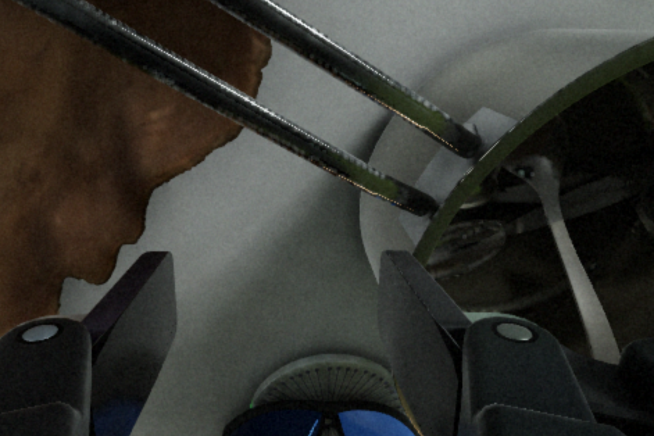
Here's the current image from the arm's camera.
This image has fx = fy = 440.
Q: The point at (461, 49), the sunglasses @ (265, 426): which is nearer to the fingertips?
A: Nearer: the point at (461, 49)
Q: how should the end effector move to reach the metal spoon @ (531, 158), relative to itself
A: The fingertips need to go 103 millimetres to the right, 22 millimetres up and 81 millimetres forward.
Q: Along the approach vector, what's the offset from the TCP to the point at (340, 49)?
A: About 7 millimetres along the axis.
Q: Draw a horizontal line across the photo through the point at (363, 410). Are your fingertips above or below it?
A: In the photo, the fingertips are above the point at (363, 410).
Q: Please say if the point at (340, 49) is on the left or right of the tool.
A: I'd say right.
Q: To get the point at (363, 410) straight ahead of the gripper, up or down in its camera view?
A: Direction: down.
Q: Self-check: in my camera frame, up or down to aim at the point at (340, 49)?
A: Should be up.
